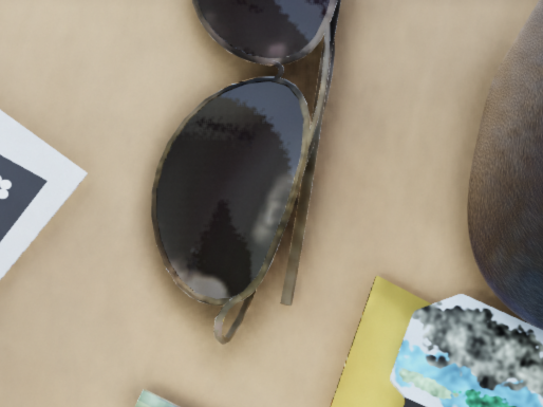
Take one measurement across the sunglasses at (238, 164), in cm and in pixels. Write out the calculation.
Actual size ≈ 4.8 cm
Edges: (163, 151), (313, 177)
Apparent size = sqrt((313 - 163)^2 + (177 - 151)^2) = 152 px
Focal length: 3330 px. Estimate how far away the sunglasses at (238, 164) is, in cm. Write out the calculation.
Depth = focal length * actual size / apparent size = 3330 * 4.8 / 152 = 105.2 cm
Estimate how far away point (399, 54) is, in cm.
108.0
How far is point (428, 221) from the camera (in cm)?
106.4
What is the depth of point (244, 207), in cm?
102.9
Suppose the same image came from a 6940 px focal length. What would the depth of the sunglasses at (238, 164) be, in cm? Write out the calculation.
Depth = focal length * actual size / apparent size = 6940 * 4.8 / 152 = 219.2 cm
